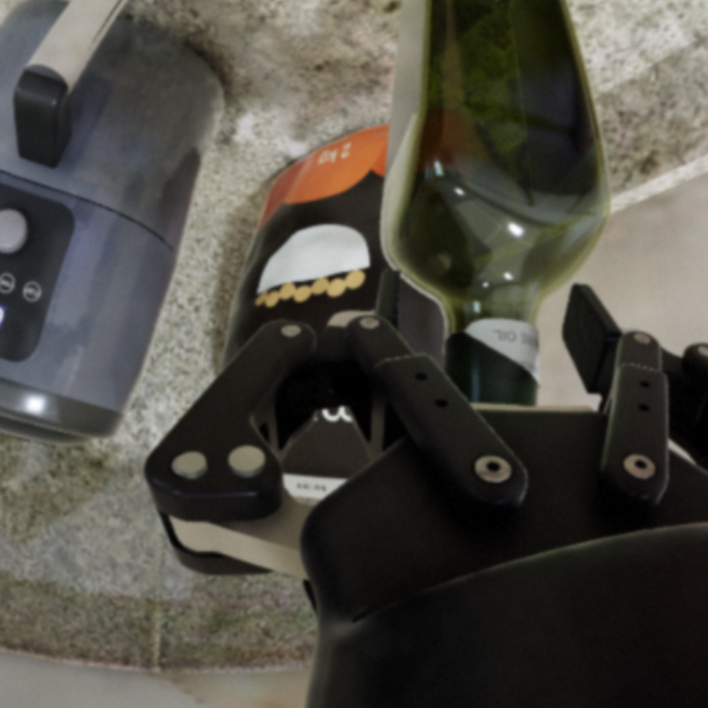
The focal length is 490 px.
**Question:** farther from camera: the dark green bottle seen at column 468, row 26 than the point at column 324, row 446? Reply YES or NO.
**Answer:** NO.

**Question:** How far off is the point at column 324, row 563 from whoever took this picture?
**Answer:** Approx. 7 cm.

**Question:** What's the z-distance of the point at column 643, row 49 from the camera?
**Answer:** Approx. 27 cm.

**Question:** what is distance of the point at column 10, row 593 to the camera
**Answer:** Approx. 40 cm.

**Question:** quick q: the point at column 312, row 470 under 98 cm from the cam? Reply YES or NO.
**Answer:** YES.

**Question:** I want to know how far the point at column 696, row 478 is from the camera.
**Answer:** Approx. 8 cm.

